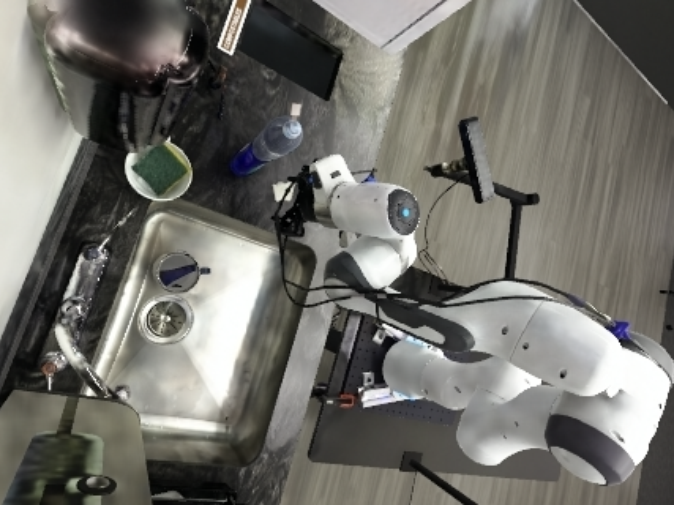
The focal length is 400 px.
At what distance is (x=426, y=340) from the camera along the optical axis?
1.913ft

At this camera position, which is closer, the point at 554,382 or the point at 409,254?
the point at 554,382

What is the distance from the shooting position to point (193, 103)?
84.9 cm

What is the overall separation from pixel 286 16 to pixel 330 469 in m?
1.968

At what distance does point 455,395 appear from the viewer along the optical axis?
92.7cm

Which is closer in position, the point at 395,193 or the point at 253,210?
the point at 395,193

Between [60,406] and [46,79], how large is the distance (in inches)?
13.13

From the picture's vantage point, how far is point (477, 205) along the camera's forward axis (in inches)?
99.24

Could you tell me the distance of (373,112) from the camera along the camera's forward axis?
1074 mm

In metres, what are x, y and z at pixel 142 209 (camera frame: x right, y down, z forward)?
(-0.389, -0.087, 0.802)

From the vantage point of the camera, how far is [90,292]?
0.743m

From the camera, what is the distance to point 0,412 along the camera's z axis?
380 mm

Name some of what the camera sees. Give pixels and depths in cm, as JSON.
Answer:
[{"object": "sponge", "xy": [164, 174], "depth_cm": 78.3}, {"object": "white bowl", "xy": [131, 157], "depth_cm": 76.0}, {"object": "dish soap bottle", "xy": [284, 136], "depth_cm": 68.9}, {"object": "sink strainer", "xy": [174, 316], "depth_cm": 99.3}, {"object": "faucet spout", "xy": [78, 360], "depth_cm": 49.9}, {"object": "white panel", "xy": [449, 8], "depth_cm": 43.5}]

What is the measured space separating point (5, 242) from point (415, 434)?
46.38 inches

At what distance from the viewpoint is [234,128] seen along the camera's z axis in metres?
0.891

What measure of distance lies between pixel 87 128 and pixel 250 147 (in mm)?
355

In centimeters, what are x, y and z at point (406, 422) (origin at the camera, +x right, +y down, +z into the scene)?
(21.6, 52.7, 123.7)

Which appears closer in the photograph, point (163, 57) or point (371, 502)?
point (163, 57)
